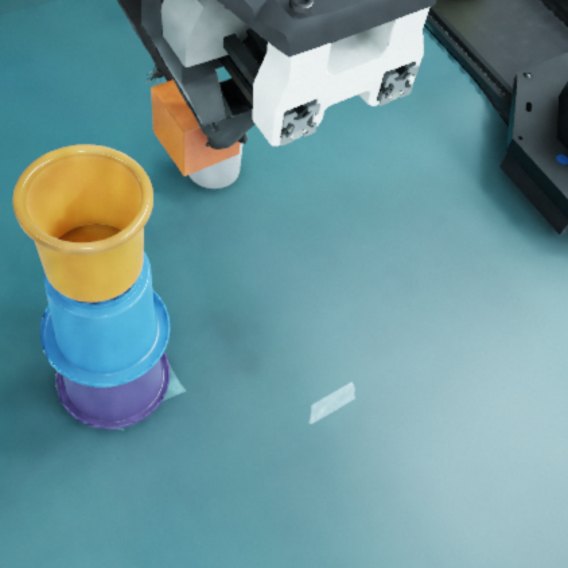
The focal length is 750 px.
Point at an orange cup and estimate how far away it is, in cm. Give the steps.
Location: (100, 225)
Opposite edges: (57, 149), (129, 287)
Size in the image = sqrt((129 - 57)^2 + (287 - 149)^2) = 156 px
True size: about 7.4 cm
Depth = focal length * true size / size in the image = 750 * 7.4 / 156 = 35.6 cm
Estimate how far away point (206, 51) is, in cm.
18.5
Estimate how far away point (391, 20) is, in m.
0.168
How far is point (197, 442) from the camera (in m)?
0.495
